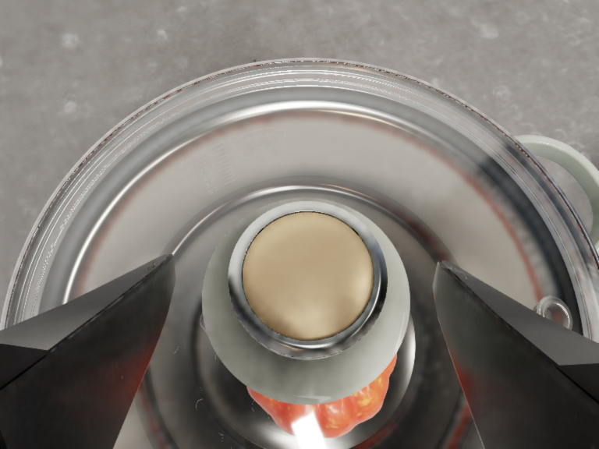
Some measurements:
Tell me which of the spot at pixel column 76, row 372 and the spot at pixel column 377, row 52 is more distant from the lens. The spot at pixel column 377, row 52
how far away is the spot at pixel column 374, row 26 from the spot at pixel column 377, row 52 1.1 inches
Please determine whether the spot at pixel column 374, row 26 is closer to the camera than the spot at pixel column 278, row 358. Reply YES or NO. NO
